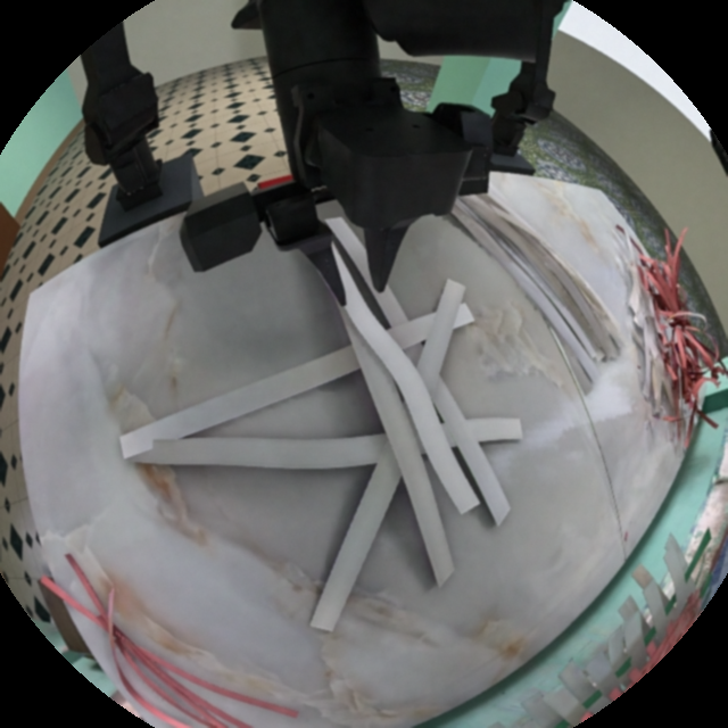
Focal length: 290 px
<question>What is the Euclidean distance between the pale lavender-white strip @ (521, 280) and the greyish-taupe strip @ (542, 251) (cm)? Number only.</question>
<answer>6.6</answer>
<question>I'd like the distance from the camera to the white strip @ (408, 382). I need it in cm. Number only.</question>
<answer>20.9</answer>
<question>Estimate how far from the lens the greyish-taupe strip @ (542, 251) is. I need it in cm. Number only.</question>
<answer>29.9</answer>
